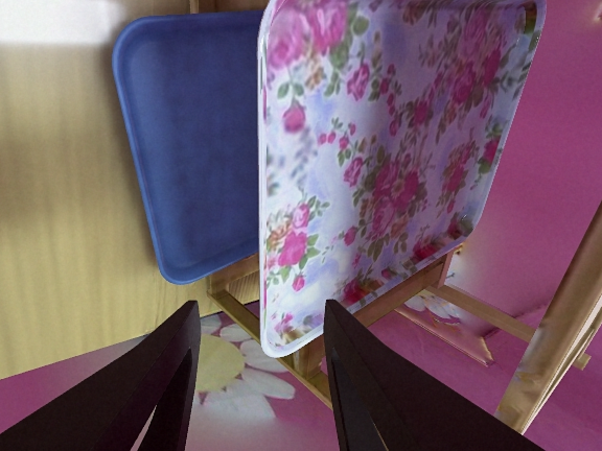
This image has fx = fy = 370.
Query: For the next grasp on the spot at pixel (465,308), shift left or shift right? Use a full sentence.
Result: To line up with the spot at pixel (465,308), the gripper must shift right.
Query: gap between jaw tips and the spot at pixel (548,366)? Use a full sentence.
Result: The straight-line distance between the gripper tips and the spot at pixel (548,366) is 13.9 cm.
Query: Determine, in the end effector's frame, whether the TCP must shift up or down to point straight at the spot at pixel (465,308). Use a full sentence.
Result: For pointing at the spot at pixel (465,308), the required vertical shift in the end effector's frame is down.
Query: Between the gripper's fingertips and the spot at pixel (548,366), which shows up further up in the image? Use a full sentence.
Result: The gripper's fingertips are further up in the image.
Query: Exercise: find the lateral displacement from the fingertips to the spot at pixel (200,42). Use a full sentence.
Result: The side-to-side move that centers the gripper on the spot at pixel (200,42) is 4.9 cm left.
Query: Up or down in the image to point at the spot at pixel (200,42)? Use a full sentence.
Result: In my own camera frame, to point at the spot at pixel (200,42) I have to go up.
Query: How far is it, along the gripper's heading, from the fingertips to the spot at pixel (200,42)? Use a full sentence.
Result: Ignoring sideways offset, the spot at pixel (200,42) is ahead of the fingertips along the gripper's axis by 22.8 cm.
